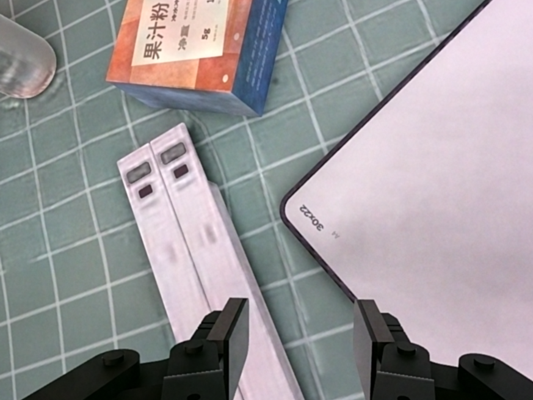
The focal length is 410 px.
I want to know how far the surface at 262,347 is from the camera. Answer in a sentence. The surface at 262,347 is at a depth of 0.247 meters.
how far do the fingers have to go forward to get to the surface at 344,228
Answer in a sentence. The along-axis distance from the fingertips to the surface at 344,228 works out to 0.111 meters.
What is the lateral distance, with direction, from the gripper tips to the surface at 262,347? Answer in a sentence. I need to move sideways to line up with the surface at 262,347, and the move is 0.025 meters left.
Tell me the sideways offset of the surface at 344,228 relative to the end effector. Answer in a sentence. The horizontal offset in the image from the tool tip to the surface at 344,228 is 0.026 meters right.
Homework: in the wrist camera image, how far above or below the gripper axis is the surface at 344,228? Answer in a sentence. The up/down move of the end effector in its own frame that lines it up with the surface at 344,228 is 0.016 meters up.
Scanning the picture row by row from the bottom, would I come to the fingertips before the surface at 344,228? Yes.
